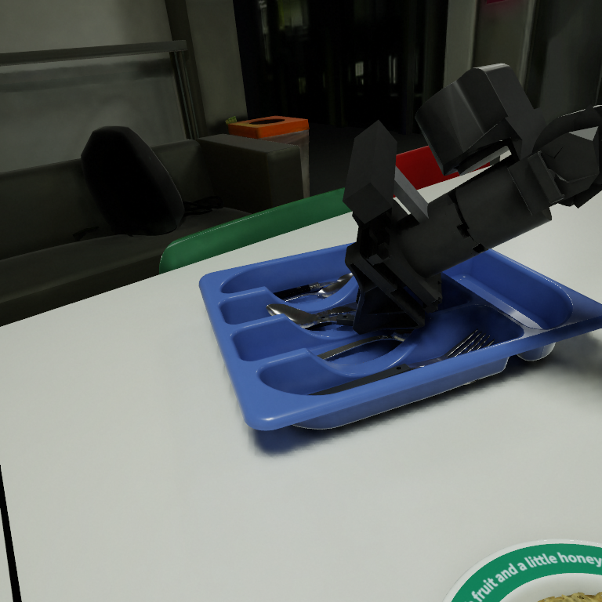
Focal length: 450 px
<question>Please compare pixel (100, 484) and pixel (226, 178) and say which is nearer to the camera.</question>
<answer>pixel (100, 484)</answer>
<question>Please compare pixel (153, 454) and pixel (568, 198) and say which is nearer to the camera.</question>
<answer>pixel (568, 198)</answer>
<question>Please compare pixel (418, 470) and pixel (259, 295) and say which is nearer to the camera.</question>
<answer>pixel (418, 470)</answer>
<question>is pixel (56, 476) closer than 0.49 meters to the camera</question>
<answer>yes</answer>
